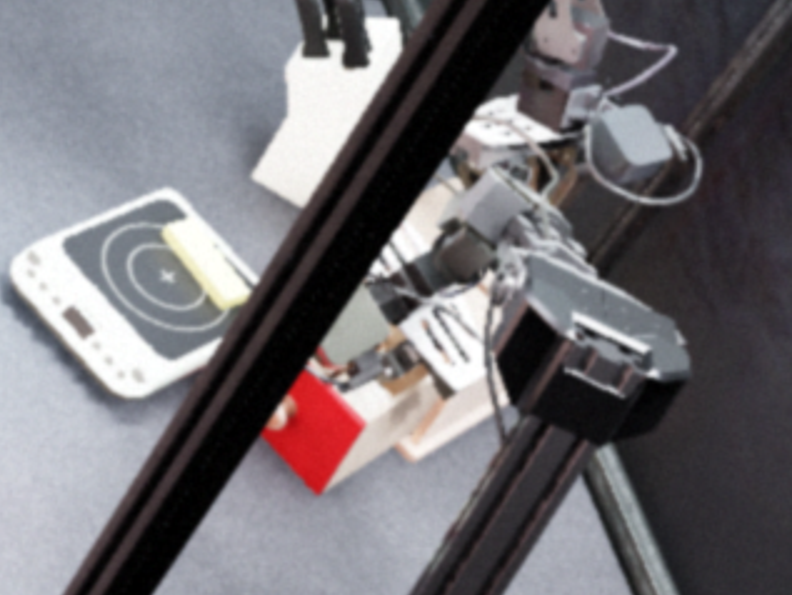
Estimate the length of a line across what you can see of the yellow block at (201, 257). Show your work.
Physical size ≈ 8.1 cm
Opposite edges: (173, 222), (239, 304)
Size in the image = √((239 - 173)² + (304 - 222)²) = 105 px
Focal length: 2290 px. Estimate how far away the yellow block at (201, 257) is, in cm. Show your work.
Distance = focal length × physical size / size in the image = 2290 × 8.1 / 105 = 176.7 cm
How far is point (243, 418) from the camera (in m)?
0.746
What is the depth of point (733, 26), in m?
1.751
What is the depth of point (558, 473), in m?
1.195
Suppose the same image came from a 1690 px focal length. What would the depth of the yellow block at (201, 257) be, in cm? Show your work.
Distance = focal length × physical size / size in the image = 1690 × 8.1 / 105 = 130.4 cm
